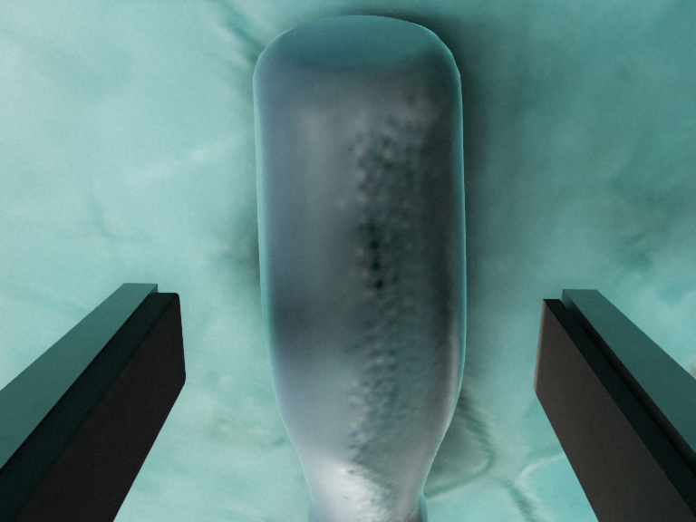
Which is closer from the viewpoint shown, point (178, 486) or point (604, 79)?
point (604, 79)

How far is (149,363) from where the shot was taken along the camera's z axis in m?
0.07

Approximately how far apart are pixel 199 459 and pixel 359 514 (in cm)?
3.6

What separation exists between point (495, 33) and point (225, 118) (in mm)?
34

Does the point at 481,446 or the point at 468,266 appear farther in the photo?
the point at 481,446

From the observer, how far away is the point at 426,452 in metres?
0.09

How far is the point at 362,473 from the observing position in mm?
84

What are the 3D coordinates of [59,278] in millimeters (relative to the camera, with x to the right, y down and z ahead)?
(-40, 2, 92)

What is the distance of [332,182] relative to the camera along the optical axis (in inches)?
2.37

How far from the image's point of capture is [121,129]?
80 millimetres

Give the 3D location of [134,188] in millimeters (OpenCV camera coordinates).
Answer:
(-28, -9, 85)

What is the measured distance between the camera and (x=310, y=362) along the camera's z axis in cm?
7.3

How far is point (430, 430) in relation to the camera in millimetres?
82

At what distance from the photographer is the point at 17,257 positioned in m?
0.09

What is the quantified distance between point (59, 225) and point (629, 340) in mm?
71
